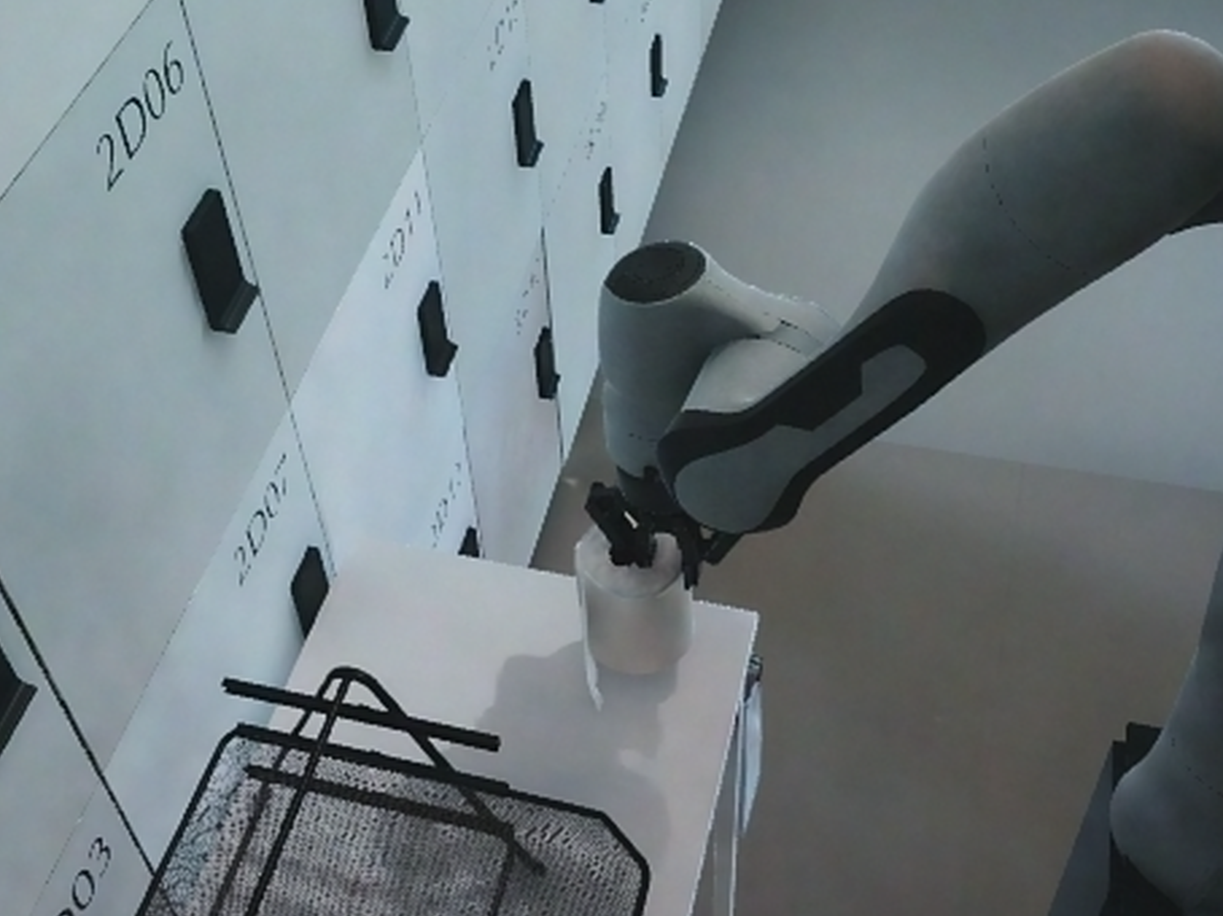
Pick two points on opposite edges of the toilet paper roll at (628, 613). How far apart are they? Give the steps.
Actual span ≈ 9.4 cm
Endpoints: (582, 619), (692, 607)
Apparent span = √((692 - 582)² + (619 - 607)²) = 111 px
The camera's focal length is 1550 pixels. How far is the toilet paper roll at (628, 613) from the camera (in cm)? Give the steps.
Depth = focal length · actual span / apparent span = 1550 · 9.4 / 111 = 131.3 cm
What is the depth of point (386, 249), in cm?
156.9
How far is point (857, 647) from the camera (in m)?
2.271
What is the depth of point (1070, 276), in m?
0.863
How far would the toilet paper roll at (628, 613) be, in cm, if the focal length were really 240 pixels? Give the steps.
Depth = focal length · actual span / apparent span = 240 · 9.4 / 111 = 20.3 cm
